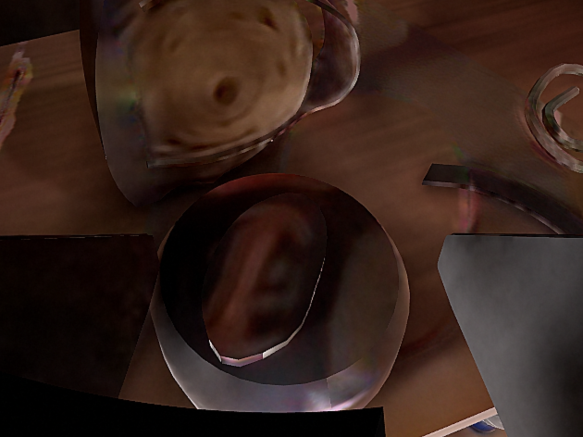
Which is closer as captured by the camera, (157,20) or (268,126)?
(157,20)

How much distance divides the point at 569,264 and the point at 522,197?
0.157 meters

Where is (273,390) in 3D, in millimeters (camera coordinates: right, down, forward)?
(-4, 42, 114)

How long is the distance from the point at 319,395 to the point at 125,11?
0.422ft

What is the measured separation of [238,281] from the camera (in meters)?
0.125

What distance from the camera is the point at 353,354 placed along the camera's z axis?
0.118 metres

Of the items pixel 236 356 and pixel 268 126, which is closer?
pixel 236 356

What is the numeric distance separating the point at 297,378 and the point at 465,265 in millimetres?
48

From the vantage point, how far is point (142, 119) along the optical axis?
0.588 ft

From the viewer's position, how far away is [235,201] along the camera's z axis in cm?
14.5

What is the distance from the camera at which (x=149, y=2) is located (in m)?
0.145

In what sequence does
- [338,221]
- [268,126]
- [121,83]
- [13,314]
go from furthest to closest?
[268,126], [121,83], [338,221], [13,314]

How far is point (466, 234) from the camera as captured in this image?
0.110m

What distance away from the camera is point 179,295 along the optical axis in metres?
0.126

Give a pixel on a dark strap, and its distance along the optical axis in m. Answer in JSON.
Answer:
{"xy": [442, 172], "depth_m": 0.224}

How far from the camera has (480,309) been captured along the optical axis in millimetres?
102

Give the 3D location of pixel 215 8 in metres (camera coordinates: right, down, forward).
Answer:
(-0.026, -0.072, 0.160)

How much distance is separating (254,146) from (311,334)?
0.373 ft
